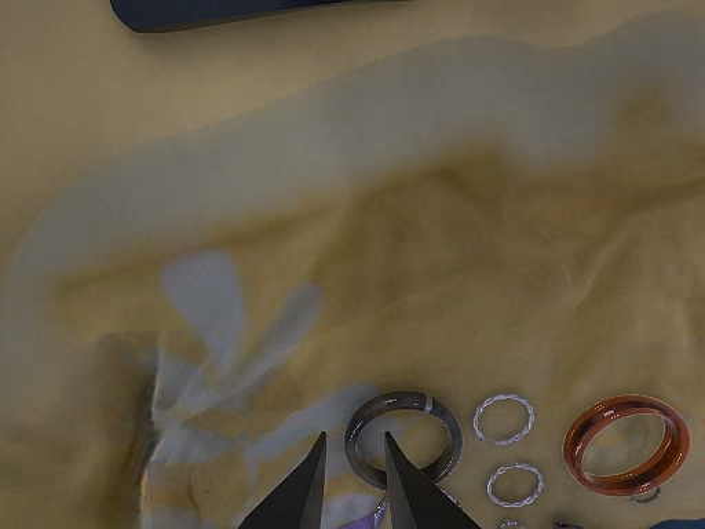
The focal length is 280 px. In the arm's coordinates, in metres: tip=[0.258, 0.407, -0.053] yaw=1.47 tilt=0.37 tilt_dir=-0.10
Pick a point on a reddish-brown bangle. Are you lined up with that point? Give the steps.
Reddish-brown bangle: at (676, 448)
Where the gripper would land: (355, 426)
Error right in the picture ≈ 0.204 m
Error up in the picture ≈ -0.020 m
Picture right, in the arm's axes = (cos(yaw), sin(yaw)) = (cos(1.47), sin(1.47)) = (0.101, 0.995)
Picture up, in the arm's axes = (-sin(yaw), cos(yaw)) = (-0.995, 0.101)
Move = error right × picture right + error up × picture up = 0.204 × (0.101, 0.995) + (-0.020) × (-0.995, 0.101) = (0.041, 0.201) m
New position = tip + move = (0.258, 0.407) + (0.041, 0.201) = (0.299, 0.608) m
Length of the move = √(0.041² + 0.201²) = 0.205 m
Lined up (within 0.02 m)? 0.205 ≥ 0.02, so no
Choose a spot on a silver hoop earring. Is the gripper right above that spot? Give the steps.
Silver hoop earring: at (537, 492)
Where the gripper would land: (355, 426)
Error right in the picture ≈ 0.128 m
Error up in the picture ≈ -0.065 m
Picture right, in the arm's axes = (cos(yaw), sin(yaw)) = (cos(1.47), sin(1.47)) = (0.101, 0.995)
Picture up, in the arm's axes = (-sin(yaw), cos(yaw)) = (-0.995, 0.101)
Move = error right × picture right + error up × picture up = 0.128 × (0.101, 0.995) + (-0.065) × (-0.995, 0.101) = (0.078, 0.121) m
New position = tip + move = (0.258, 0.407) + (0.078, 0.121) = (0.336, 0.528) m
Length of the move = √(0.078² + 0.121²) = 0.144 m
Lined up (within 0.02 m)? 0.144 ≥ 0.02, so no
